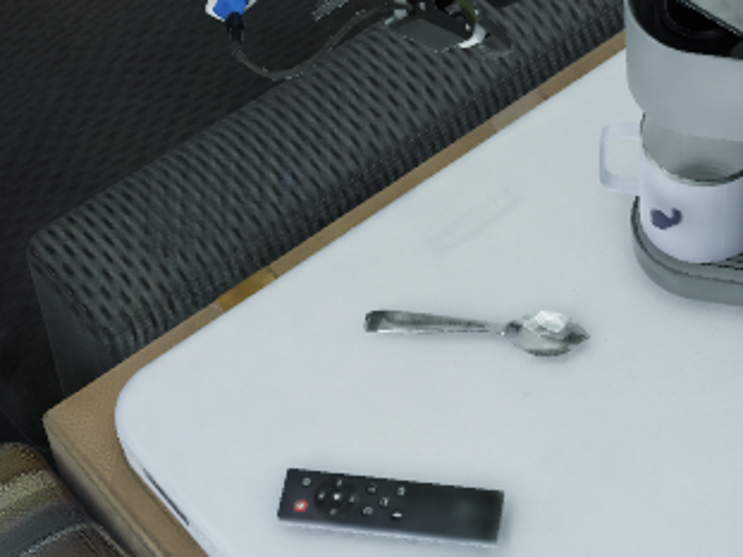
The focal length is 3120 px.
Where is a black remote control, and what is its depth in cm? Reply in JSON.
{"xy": [469, 524], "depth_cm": 208.8}
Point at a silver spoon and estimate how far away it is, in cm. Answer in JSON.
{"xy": [545, 326], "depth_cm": 220.0}
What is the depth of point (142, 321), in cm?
232.0
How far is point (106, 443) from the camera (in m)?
2.21
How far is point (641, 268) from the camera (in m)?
2.22
